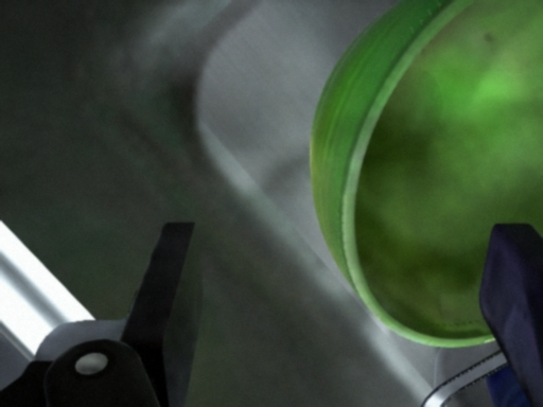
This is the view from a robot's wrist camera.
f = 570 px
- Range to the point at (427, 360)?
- Around 319 mm.
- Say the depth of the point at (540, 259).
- Around 97 mm.
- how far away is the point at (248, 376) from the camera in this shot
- Around 244 mm.
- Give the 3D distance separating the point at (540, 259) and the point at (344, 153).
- Around 82 mm.
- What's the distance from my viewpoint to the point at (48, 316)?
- Around 187 mm.
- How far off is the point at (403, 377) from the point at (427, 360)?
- Around 17 mm.
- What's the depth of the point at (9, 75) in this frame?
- Around 210 mm.
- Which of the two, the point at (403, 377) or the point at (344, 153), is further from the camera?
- The point at (403, 377).
